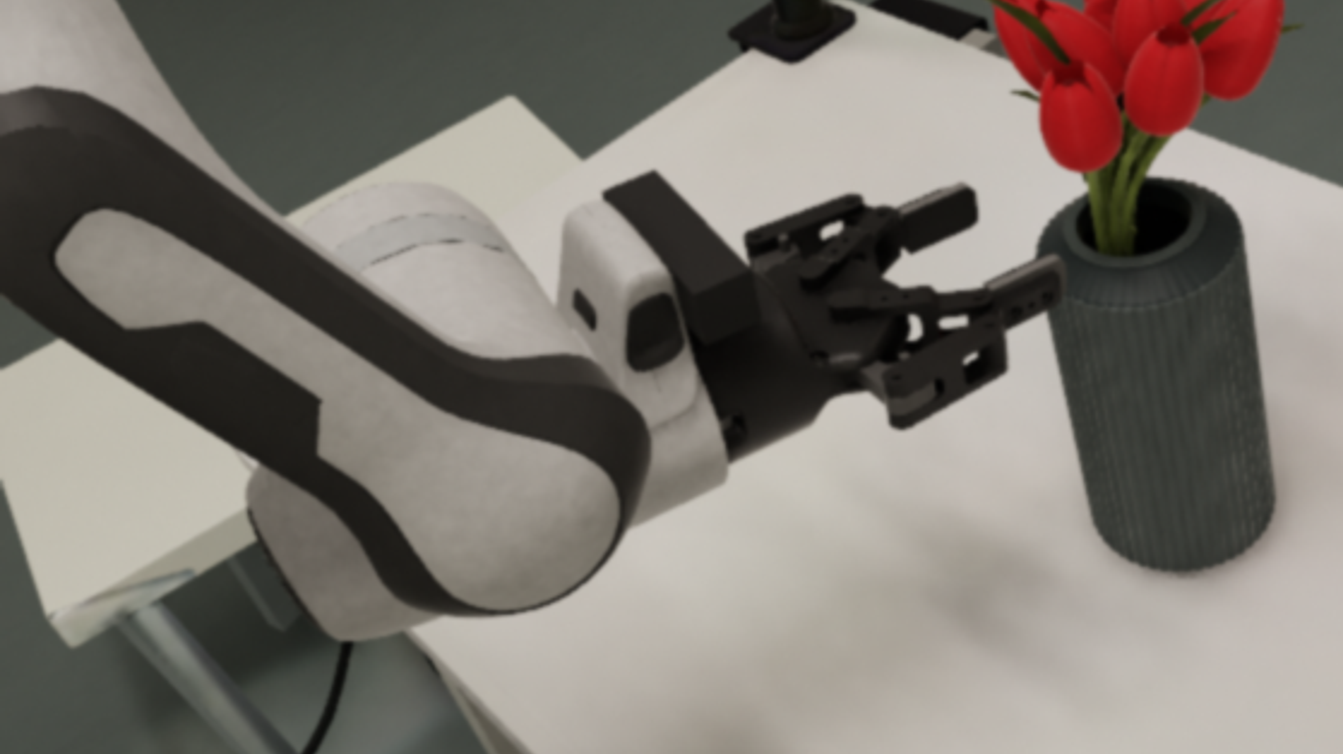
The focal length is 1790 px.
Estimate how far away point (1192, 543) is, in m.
0.892
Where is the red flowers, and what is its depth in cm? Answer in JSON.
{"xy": [1137, 22], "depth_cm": 73.9}
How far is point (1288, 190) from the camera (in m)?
1.115
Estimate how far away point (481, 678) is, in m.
0.982
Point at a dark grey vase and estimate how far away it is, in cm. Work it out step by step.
Position in the image: (1192, 392)
Endpoints: (1064, 393), (1258, 357)
Apparent size = √((1258 - 1064)² + (393 - 357)²) = 197 px
Actual size ≈ 9.3 cm
Distance from the camera = focal length · actual size / apparent size = 1790 · 9.3 / 197 = 84.5 cm
